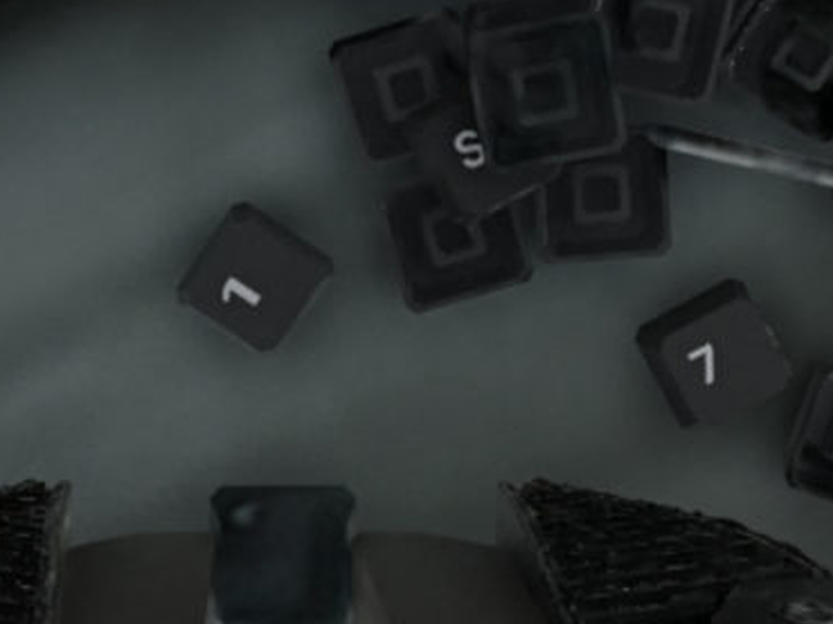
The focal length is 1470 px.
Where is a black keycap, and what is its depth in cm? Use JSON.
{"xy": [719, 352], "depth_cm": 19.3}
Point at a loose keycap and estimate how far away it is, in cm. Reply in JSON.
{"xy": [300, 571], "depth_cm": 16.7}
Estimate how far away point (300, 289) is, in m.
0.192
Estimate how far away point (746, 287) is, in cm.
19.6
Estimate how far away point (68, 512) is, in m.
0.161
